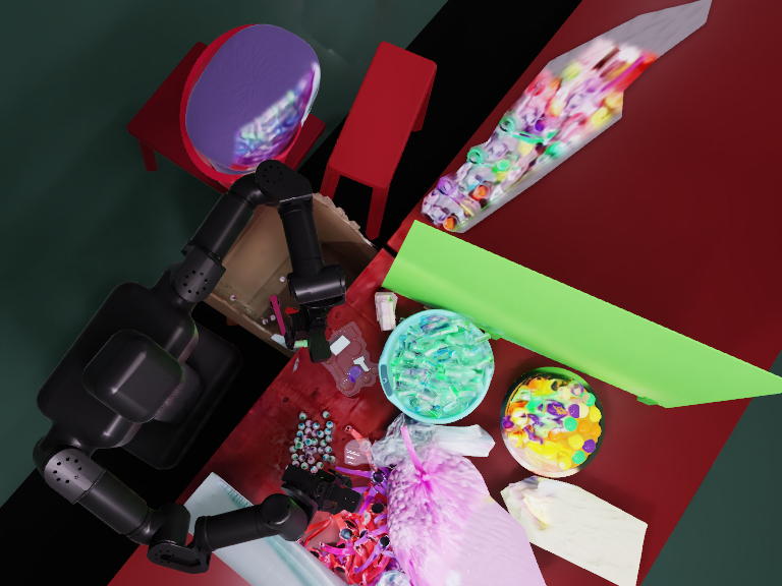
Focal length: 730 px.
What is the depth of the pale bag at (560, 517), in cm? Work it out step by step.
Actual size ≈ 39.6 cm
Endpoints: (503, 489), (640, 556)
Size in pixels = √((640 − 503)² + (556 − 489)²) = 153 px
Depth = focal length × actual size ÷ size in pixels = 730 × 39.6 ÷ 153 = 188.9 cm
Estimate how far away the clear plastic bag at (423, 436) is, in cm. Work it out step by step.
Actual size ≈ 37.3 cm
Endpoints: (346, 444), (483, 430)
Size in pixels = √((483 − 346)² + (444 − 430)²) = 138 px
Depth = focal length × actual size ÷ size in pixels = 730 × 37.3 ÷ 138 = 197.3 cm
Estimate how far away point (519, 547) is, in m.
1.805
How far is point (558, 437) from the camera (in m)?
1.931
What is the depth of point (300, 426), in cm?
197.3
